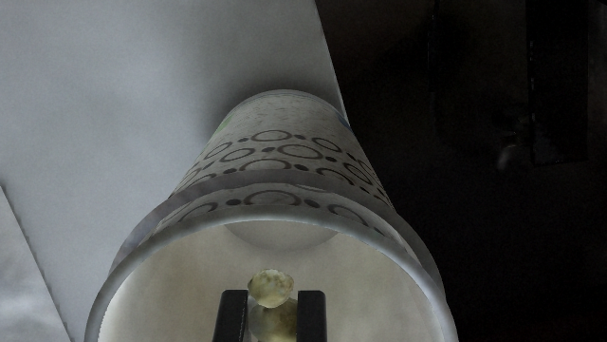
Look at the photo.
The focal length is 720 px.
Aligning the fingers with the paper cup near (x=305, y=137), as seen in the wrist camera, takes a vertical move of 3.2 cm up.
Lining my fingers up with the paper cup near (x=305, y=137) takes a sideways move of 0.8 cm right.
In the pointing direction, the distance still to close between the jaws and the paper cup near (x=305, y=137) is 4.5 cm.
